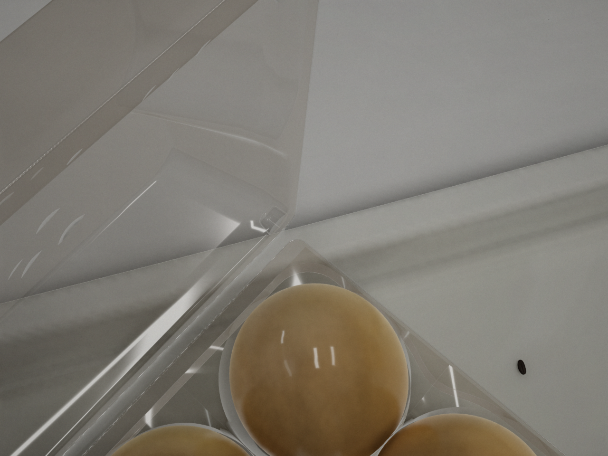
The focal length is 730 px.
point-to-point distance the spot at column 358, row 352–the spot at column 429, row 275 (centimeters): 7.9
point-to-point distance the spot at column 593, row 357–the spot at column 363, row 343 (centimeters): 9.8
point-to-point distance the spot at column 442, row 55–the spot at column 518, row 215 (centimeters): 8.3
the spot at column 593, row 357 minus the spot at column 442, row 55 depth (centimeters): -5.2
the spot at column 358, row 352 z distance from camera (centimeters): 16.0
